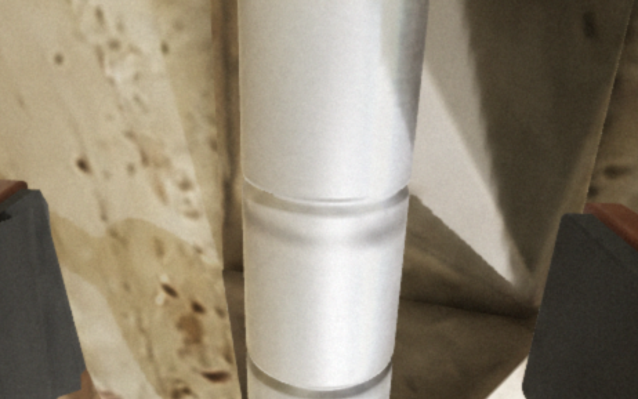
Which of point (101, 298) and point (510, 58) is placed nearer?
point (510, 58)

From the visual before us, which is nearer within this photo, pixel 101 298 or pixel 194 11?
pixel 194 11

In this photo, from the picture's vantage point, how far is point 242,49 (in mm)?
79

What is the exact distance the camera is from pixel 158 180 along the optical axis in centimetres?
22.0

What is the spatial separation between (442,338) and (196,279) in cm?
10.6

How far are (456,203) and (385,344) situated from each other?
103mm

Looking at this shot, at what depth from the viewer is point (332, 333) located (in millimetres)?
86

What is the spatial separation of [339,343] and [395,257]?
0.016 m

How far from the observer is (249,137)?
3.22 inches

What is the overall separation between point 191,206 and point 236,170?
28 millimetres

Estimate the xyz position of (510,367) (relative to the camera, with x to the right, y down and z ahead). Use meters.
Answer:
(0.057, 0.051, 0.165)

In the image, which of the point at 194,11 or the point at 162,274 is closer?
the point at 194,11

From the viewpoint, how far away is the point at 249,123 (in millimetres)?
81

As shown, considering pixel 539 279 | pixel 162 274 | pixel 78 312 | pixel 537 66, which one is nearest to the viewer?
pixel 537 66

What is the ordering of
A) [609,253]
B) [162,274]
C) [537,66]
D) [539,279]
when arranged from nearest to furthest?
[609,253] < [537,66] < [539,279] < [162,274]

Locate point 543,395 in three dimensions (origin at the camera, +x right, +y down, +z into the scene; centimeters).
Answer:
(2.6, 2.3, 6.5)

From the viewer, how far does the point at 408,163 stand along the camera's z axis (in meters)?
0.084

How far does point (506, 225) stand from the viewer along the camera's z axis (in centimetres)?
18.6

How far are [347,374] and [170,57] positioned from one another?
14.8 centimetres

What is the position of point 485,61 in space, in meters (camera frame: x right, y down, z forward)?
(0.050, -0.042, 0.171)

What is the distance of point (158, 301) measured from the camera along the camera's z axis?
24.1 centimetres

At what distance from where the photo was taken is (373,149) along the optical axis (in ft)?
0.254
